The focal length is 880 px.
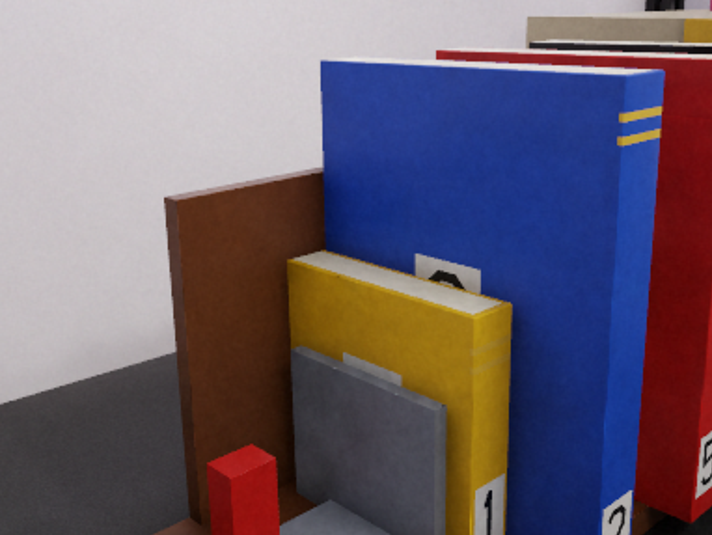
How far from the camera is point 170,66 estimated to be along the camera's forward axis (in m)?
0.603

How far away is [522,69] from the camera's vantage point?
12.63 inches

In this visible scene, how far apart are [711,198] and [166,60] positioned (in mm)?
382

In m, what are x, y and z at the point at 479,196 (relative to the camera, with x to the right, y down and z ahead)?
(0.049, -0.028, 0.347)

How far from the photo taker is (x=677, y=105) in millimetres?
362

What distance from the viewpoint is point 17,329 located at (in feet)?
1.882

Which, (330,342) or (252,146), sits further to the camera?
(252,146)

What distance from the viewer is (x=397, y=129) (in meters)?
0.372

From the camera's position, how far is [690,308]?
0.379 m

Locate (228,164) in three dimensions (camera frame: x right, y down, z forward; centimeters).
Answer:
(-9.5, -7.6, 65.1)

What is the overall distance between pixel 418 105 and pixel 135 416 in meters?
0.295

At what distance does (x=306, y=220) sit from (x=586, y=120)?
0.153 m

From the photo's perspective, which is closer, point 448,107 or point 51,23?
point 448,107

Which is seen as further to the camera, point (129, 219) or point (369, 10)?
point (369, 10)

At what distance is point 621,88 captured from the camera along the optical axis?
29.3 cm

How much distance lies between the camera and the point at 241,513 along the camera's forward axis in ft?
1.108

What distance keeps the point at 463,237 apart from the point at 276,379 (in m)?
0.123
